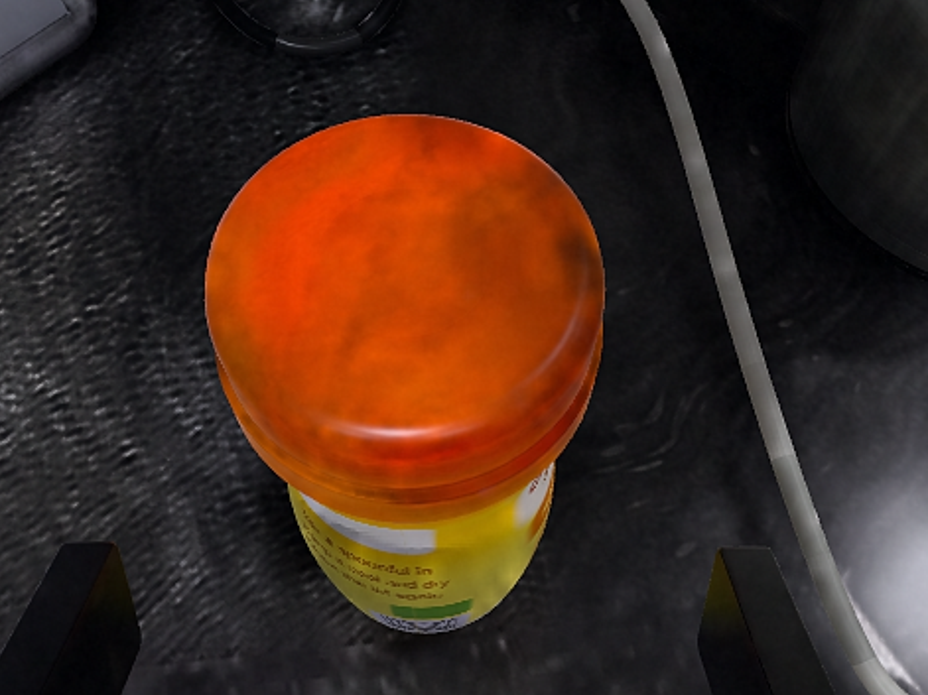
Question: How far would the fingers have to move in a straight line to touch pixel column 550, row 613? Report lengths in millimeters. Leave out the unit.
Answer: 167

